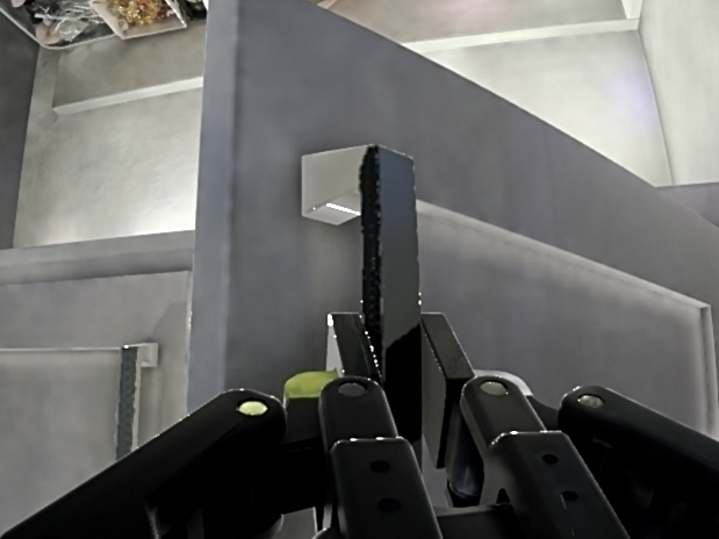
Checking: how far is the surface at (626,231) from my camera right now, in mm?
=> Roughly 324 mm.
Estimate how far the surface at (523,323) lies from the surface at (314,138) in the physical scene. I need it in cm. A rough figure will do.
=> Roughly 11 cm.
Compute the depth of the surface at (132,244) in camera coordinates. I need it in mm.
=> Roughly 555 mm.
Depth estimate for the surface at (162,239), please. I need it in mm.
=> Roughly 550 mm.
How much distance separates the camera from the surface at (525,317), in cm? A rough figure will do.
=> Roughly 26 cm.
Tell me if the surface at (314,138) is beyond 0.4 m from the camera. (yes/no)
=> No.
